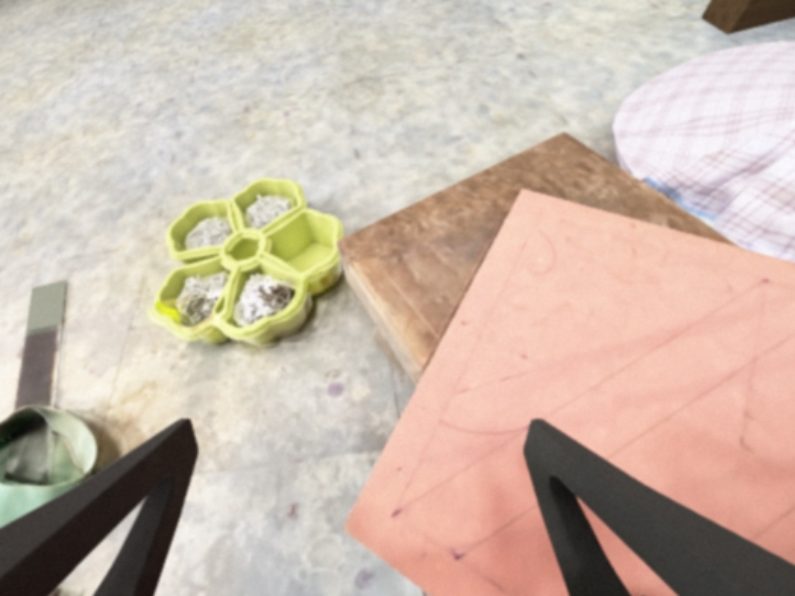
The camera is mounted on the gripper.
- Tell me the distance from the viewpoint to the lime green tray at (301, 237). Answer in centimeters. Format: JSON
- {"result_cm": 46.5}
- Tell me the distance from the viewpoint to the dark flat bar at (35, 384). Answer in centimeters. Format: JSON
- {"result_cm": 43.3}
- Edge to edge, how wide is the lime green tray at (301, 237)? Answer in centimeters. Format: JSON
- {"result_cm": 20.5}
